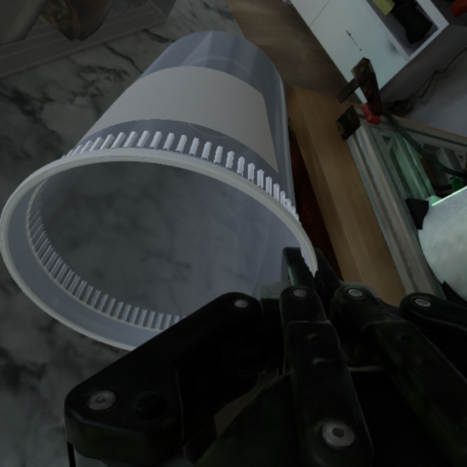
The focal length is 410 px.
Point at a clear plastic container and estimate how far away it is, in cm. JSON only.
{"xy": [186, 138], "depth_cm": 13.5}
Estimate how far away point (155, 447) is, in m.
0.075
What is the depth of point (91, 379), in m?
0.086
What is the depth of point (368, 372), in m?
0.095
